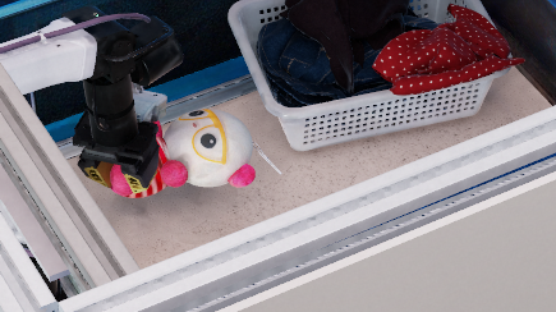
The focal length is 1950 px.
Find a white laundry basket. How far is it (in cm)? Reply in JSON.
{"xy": [298, 138], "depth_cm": 265.9}
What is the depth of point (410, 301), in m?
1.21
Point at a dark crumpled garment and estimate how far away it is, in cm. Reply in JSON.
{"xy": [322, 5], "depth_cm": 268.3}
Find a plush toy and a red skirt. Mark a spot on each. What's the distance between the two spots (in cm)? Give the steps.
Plush toy: pixel (206, 154), depth ≈ 248.4 cm
Red skirt: pixel (467, 56), depth ≈ 262.6 cm
Gap in the image plane ≈ 35.8 cm
Depth gap = 262.6 - 248.4 = 14.2 cm
Straight-line distance = √(gap in the image plane² + depth gap²) = √(35.8² + 14.2²) = 38.5 cm
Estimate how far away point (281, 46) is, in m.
2.73
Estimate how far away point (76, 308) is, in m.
1.12
